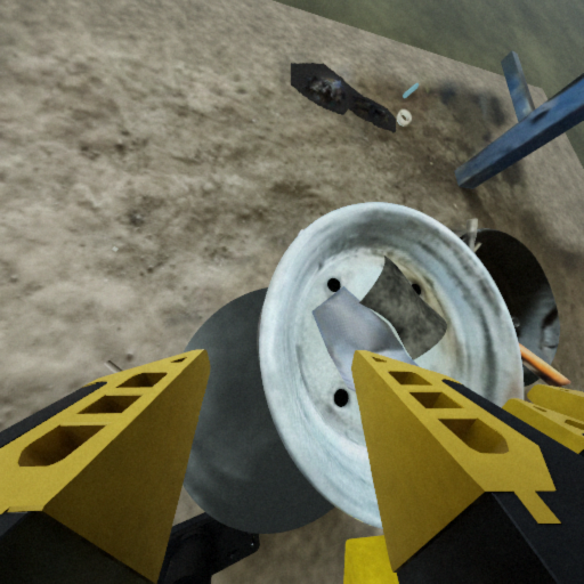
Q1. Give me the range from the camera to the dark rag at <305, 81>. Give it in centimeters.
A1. 61.2 centimeters

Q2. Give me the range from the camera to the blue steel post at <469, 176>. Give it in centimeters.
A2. 68.7 centimeters

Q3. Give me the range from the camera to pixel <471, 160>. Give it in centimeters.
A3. 68.0 centimeters

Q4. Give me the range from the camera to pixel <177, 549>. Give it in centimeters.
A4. 28.2 centimeters

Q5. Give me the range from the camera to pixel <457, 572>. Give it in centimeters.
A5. 3.7 centimeters

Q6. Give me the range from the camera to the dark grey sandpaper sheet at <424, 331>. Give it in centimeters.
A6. 15.0 centimeters

